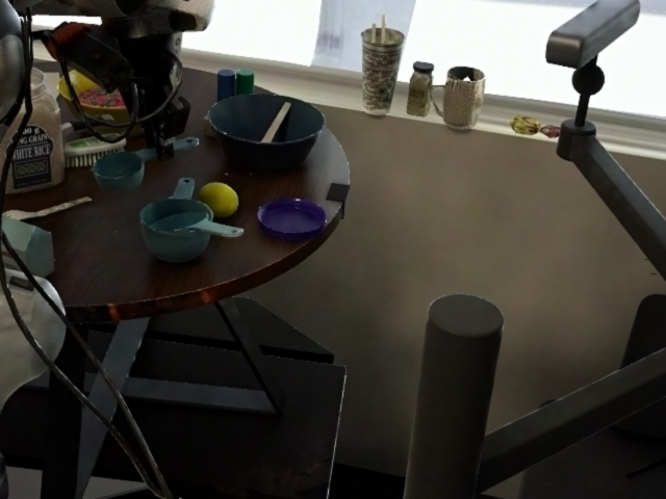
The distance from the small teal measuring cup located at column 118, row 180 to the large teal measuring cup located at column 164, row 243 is 0.10 m.
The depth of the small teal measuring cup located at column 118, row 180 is 1.33 m.
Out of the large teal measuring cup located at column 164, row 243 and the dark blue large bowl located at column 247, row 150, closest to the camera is the large teal measuring cup.
